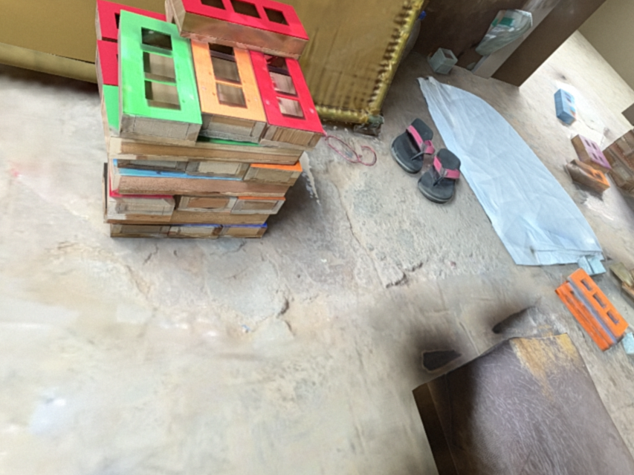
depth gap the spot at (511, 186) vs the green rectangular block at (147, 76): 81.2 centimetres
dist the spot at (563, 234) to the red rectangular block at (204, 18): 120.4 centimetres
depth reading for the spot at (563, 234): 126.7 centimetres
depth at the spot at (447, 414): 68.7 centimetres
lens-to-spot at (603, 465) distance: 78.0 centimetres
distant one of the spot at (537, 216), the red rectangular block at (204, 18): the spot at (537, 216)
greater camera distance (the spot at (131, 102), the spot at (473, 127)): the spot at (473, 127)
